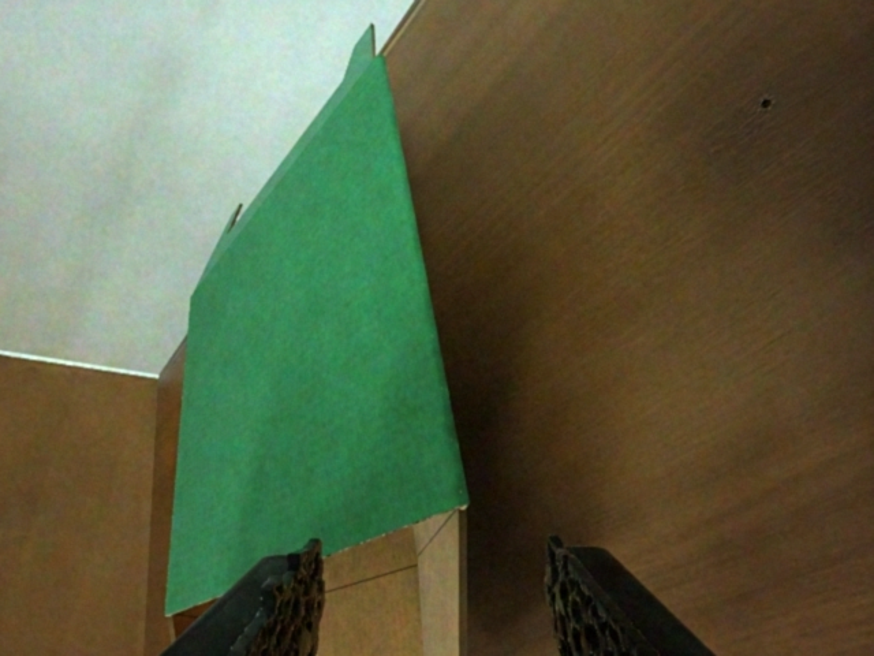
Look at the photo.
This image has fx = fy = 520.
finger-to-point at [305, 193] gap ... 0.232 meters
the point at [613, 26] forward offset from the jaw tips along the approach axis ... 0.208 meters
the point at [693, 453] distance from lens ... 0.175 meters
horizontal and vertical TCP correction for the point at [613, 26] ... 0.081 meters right, then 0.116 meters up
